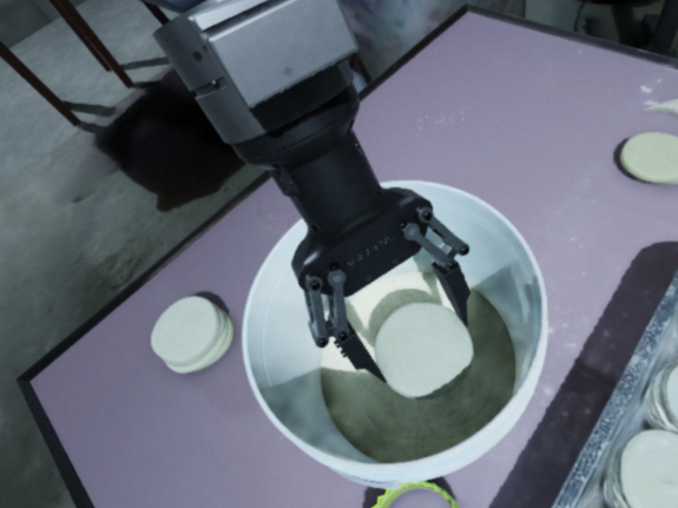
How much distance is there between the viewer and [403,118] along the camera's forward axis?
24.16 inches

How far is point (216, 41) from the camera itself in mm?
124

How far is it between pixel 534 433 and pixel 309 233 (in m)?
0.276

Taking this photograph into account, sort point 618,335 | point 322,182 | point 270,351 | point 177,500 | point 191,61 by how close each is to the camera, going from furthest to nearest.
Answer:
point 177,500 → point 618,335 → point 270,351 → point 322,182 → point 191,61

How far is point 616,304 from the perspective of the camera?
387mm

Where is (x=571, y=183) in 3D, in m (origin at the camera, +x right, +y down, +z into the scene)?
(0.284, -0.086, 0.472)

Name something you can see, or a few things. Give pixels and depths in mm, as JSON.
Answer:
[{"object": "white bucket", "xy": [281, 363], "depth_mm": 326}, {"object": "pale dough round", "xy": [434, 364], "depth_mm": 303}]

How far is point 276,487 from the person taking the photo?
1.331 feet

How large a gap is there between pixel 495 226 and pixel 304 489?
0.290 metres

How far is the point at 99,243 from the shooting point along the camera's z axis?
1.855 meters

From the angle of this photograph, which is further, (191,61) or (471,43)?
(471,43)

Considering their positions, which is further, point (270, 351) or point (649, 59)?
point (649, 59)

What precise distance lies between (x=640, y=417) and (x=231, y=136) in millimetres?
385

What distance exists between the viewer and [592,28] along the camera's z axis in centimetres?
157.7

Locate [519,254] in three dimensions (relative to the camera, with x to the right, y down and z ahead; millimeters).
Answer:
(125, 0, 273)

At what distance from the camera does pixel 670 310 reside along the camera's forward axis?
314mm

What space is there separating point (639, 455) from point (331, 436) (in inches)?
8.74

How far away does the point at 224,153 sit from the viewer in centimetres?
190.2
